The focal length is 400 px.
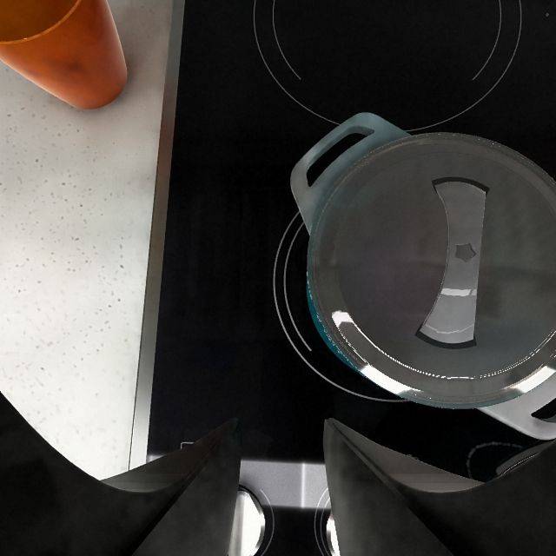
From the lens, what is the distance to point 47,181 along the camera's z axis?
0.879 feet

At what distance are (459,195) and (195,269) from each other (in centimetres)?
15.6

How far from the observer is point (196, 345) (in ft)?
0.787

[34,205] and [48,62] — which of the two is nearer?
[48,62]

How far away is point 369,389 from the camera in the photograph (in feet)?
0.757

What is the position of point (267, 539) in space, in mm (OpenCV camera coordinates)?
(-6, 145, 220)

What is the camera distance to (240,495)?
21.6cm

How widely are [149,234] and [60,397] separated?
114 mm

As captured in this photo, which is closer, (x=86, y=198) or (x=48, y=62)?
(x=48, y=62)

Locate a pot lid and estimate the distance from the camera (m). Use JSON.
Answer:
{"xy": [410, 243], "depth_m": 0.154}

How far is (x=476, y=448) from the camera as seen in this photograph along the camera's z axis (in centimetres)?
17.6

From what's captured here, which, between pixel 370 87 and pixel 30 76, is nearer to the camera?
pixel 30 76

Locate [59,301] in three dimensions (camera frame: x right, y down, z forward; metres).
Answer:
(-0.140, 0.015, 0.253)

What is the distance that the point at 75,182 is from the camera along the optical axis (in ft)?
0.875

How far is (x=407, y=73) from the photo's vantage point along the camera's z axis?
26.3cm

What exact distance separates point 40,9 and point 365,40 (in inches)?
8.31

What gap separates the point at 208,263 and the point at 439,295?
0.482 ft

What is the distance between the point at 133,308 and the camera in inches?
9.86
